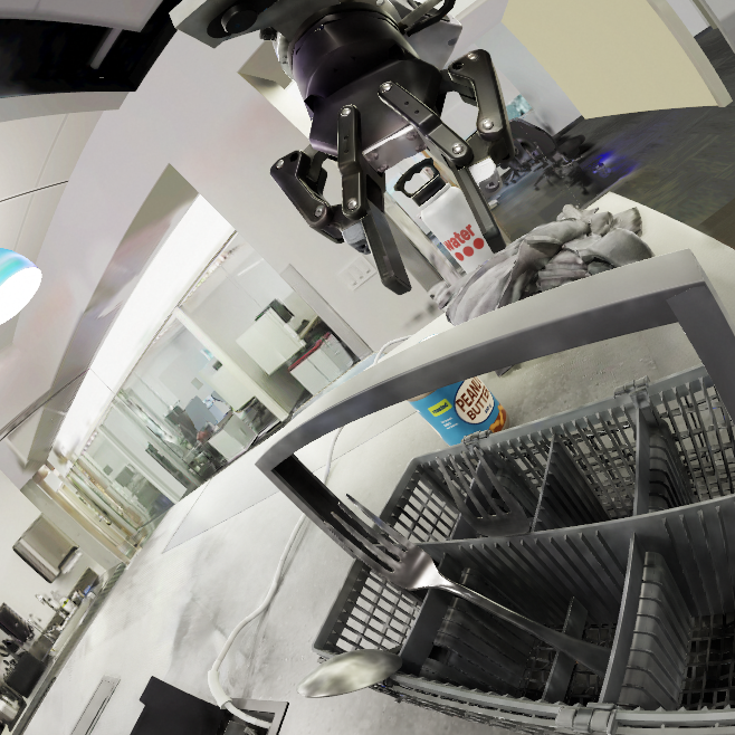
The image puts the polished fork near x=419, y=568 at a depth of 0.20 meters.
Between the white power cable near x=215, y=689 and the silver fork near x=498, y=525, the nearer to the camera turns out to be the silver fork.
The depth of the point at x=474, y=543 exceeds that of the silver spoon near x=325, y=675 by 0.05 meters.
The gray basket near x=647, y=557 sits 0.14 meters from the camera.
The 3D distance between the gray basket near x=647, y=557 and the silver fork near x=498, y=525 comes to 0.07 meters.
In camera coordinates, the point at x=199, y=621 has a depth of 0.58 meters.
